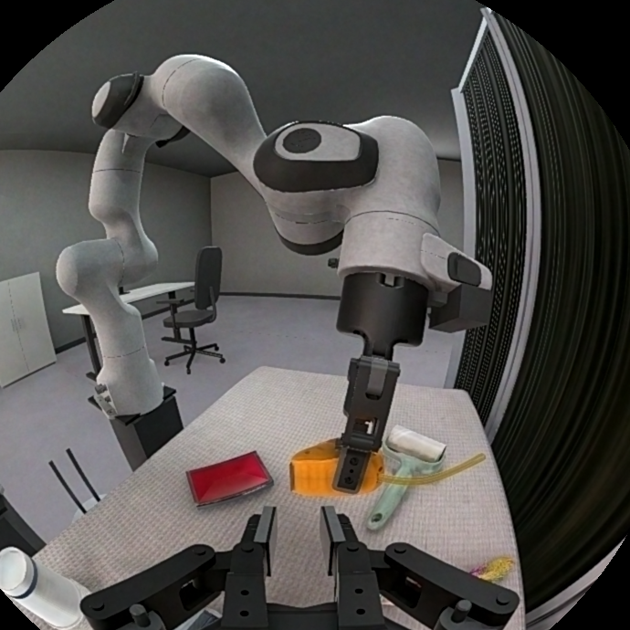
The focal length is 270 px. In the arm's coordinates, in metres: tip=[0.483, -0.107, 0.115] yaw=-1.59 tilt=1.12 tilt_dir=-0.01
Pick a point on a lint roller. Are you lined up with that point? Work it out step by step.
Lint roller: at (416, 446)
Spot straight below the gripper: (300, 605)
Offset right in the image ≈ 0.192 m
Offset up in the image ≈ 0.221 m
Image right, in the arm's axes = (cos(yaw), sin(yaw)) = (cos(-1.59), sin(-1.59)) = (-0.019, -1.000)
Image up, in the arm's axes = (-sin(yaw), cos(yaw)) = (1.000, -0.019)
Move = offset right × image right + offset up × image up = 0.192 × (-0.019, -1.000) + 0.221 × (1.000, -0.019) = (0.217, -0.196) m
Goal = tip + move = (0.483, -0.107) + (0.217, -0.196) = (0.700, -0.303) m
Length of the move = √(0.217² + (-0.196)²) = 0.292 m
Lined up (within 0.02 m)? 0.292 ≥ 0.02, so no
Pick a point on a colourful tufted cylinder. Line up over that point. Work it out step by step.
Colourful tufted cylinder: at (498, 561)
Spot straight below the gripper: (300, 605)
Offset right in the image ≈ 0.239 m
Offset up in the image ≈ -0.006 m, after correcting for the viewing angle (in raw pixels, the point is above the landing spot)
Image right, in the arm's axes = (cos(yaw), sin(yaw)) = (cos(-1.59), sin(-1.59)) = (-0.019, -1.000)
Image up, in the arm's axes = (-sin(yaw), cos(yaw)) = (1.000, -0.019)
Move = offset right × image right + offset up × image up = 0.239 × (-0.019, -1.000) + (-0.006) × (1.000, -0.019) = (-0.011, -0.239) m
Goal = tip + move = (0.483, -0.107) + (-0.011, -0.239) = (0.472, -0.346) m
Length of the move = √((-0.011)² + (-0.239)²) = 0.239 m
Already lined up (within 0.02 m)? 0.239 ≥ 0.02, so no
